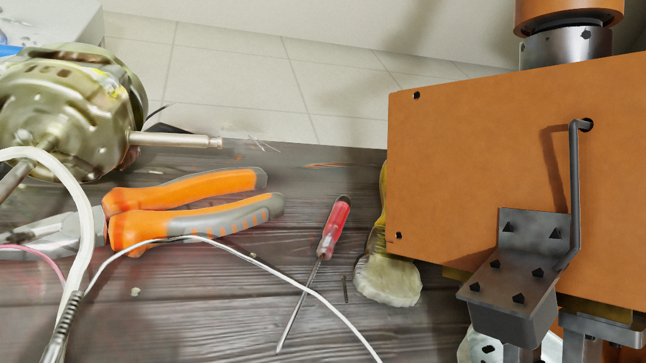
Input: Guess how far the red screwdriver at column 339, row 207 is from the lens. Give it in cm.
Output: 36.5 centimeters
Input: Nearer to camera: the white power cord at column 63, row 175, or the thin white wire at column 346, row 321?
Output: the white power cord
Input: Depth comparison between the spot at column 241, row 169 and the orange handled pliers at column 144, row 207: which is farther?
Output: the spot at column 241, row 169
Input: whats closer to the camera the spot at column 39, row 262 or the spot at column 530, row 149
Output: the spot at column 530, row 149
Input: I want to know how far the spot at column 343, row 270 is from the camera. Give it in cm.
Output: 32.6 centimeters
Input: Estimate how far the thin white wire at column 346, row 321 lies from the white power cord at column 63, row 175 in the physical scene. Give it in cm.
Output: 20.4 centimeters
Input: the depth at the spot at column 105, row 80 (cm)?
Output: 29.7 centimeters
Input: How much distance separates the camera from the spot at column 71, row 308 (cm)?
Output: 19.1 centimeters
